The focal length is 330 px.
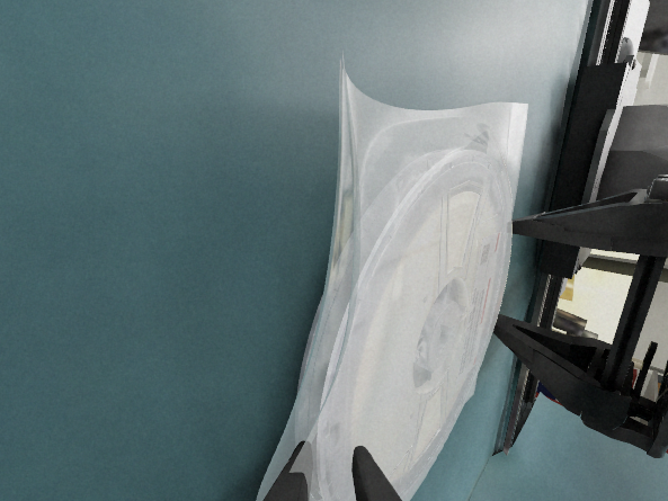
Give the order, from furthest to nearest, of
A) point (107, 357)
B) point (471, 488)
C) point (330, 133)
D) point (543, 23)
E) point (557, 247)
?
1. point (471, 488)
2. point (557, 247)
3. point (543, 23)
4. point (330, 133)
5. point (107, 357)

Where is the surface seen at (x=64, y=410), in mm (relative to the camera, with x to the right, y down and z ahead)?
(-47, 28, 57)

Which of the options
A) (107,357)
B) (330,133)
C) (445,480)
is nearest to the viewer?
(107,357)

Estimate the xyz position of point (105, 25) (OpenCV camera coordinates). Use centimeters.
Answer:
(-3.5, -3.4, 4.9)

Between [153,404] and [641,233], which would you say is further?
[641,233]

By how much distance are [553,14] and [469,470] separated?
0.429 metres

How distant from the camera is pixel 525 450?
0.464 meters

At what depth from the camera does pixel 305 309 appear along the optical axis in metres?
0.098

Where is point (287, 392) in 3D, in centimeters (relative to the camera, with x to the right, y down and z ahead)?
(-1.4, 4.4, 10.1)

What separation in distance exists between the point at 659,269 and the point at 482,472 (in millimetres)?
405

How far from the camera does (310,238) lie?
9.3 cm

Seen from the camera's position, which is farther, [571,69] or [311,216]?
[571,69]

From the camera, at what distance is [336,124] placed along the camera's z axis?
9.0 cm

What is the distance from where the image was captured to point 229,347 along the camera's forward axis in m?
0.080

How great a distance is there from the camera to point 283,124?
77 millimetres

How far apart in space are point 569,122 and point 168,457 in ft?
1.298

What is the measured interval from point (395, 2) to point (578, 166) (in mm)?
272

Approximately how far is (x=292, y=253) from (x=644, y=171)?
337mm

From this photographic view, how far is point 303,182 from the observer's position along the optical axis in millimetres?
86

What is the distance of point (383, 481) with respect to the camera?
0.288 ft

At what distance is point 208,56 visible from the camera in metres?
0.062

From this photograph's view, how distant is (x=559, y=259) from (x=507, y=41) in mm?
227

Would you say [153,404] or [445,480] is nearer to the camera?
[153,404]
